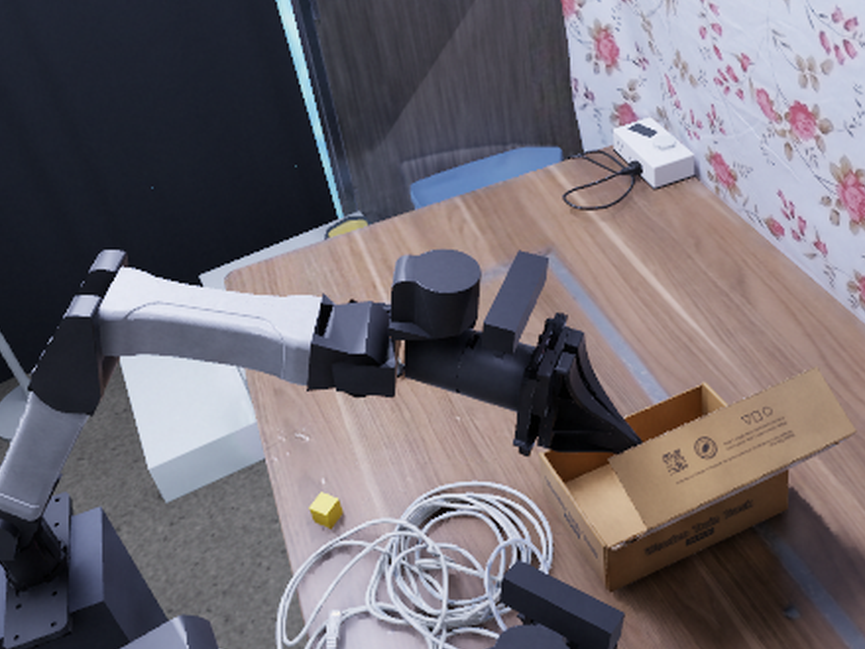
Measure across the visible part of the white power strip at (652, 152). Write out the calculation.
Physical size ≈ 9.5 cm
Opposite edges: (625, 162), (682, 143)
Size in pixels = √((682 - 625)² + (162 - 143)²) = 60 px
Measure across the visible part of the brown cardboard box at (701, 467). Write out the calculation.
Physical size ≈ 15.6 cm
Opposite edges: (669, 397), (733, 534)
Size in pixels = √((733 - 669)² + (534 - 397)²) = 151 px
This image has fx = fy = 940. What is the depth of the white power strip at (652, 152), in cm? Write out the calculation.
Distance from the camera = focal length × physical size / size in pixels = 940 × 9.5 / 60 = 148.8 cm
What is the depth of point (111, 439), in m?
2.508
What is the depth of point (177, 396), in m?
2.393
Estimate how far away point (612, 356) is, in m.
1.171
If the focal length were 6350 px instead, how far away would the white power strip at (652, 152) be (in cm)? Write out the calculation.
Distance from the camera = focal length × physical size / size in pixels = 6350 × 9.5 / 60 = 1005.4 cm
